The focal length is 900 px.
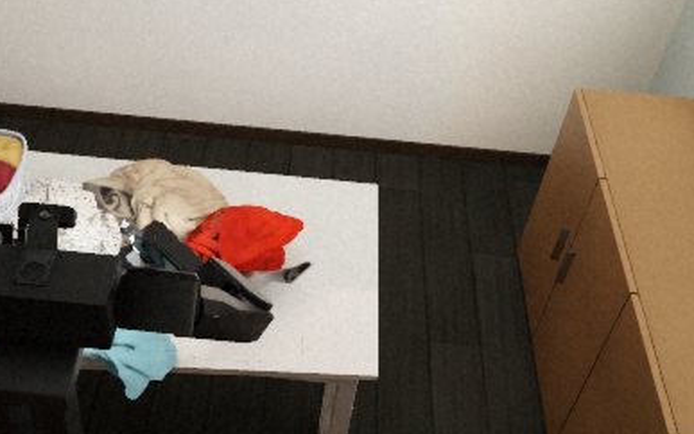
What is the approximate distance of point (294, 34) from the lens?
347.3 cm

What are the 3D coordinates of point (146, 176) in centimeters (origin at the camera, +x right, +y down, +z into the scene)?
(-51.4, -10.3, 227.9)

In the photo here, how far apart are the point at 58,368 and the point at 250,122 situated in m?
2.428

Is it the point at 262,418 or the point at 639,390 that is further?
the point at 262,418

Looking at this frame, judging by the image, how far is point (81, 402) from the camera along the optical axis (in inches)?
111.01

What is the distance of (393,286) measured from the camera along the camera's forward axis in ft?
10.937

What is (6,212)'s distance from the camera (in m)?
2.157

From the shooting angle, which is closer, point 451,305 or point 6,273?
point 6,273

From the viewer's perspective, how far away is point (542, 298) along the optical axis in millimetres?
3092

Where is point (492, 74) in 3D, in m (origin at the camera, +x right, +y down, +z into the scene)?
(0.565, -0.558, 3.591)

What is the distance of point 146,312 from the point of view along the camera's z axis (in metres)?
1.422

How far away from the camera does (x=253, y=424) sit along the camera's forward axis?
2.846 meters

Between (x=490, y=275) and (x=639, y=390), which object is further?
(x=490, y=275)

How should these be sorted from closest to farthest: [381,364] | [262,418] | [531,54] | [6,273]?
1. [6,273]
2. [262,418]
3. [381,364]
4. [531,54]

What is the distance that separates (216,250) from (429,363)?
45.97 inches

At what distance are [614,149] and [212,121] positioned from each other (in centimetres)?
171.0

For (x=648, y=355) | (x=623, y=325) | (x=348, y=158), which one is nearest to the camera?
(x=648, y=355)

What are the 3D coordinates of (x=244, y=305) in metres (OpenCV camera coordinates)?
(-0.197, 0.171, 1.733)

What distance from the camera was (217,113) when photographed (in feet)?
12.289

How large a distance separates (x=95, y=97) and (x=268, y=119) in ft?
2.382

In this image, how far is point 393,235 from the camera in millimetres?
3519

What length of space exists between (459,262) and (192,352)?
61.68 inches

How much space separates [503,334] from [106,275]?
204.7 cm
